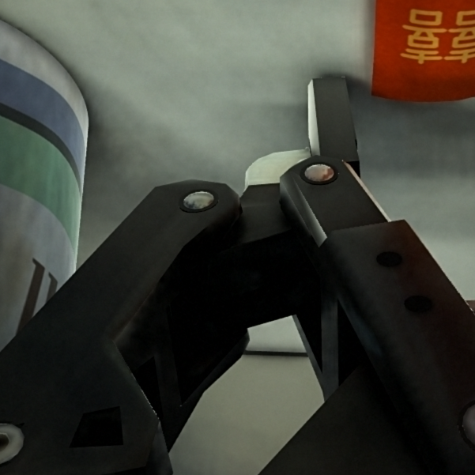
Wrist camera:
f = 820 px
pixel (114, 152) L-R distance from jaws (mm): left by 69
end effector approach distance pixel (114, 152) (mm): 17
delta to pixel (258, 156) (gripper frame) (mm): left by 36; down by 16; forward by 15
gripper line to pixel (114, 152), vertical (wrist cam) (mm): down by 15
